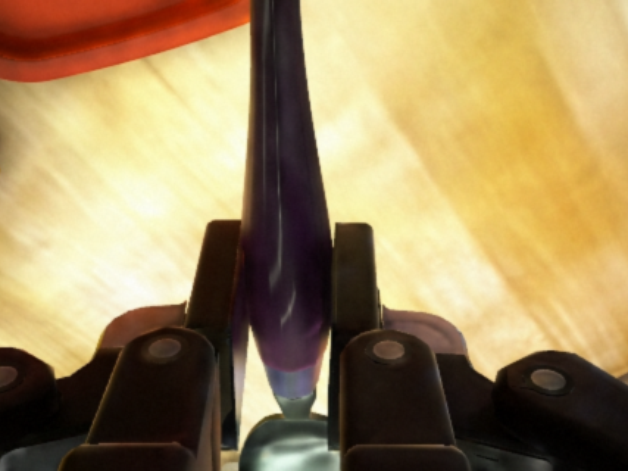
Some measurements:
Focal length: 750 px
Operator: Tell me the distance from the viewpoint to the point at [559, 373].
Robot: 89 millimeters
Operator: Quick one: the point at [86, 40] or the point at [343, 302], which is farther out from the camera?
Robot: the point at [86, 40]
Operator: Distance of the point at [271, 2] from the lens?
Robot: 89 millimeters
Operator: Estimate the real-world distance between the point at [377, 433] and the point at [559, 373].
Robot: 25 millimeters
Operator: Give me the depth of the point at [377, 433].
Robot: 79 millimeters
Operator: Judging from the image, how far is the point at [271, 2] from the point at [343, 302]?
Robot: 43 millimeters
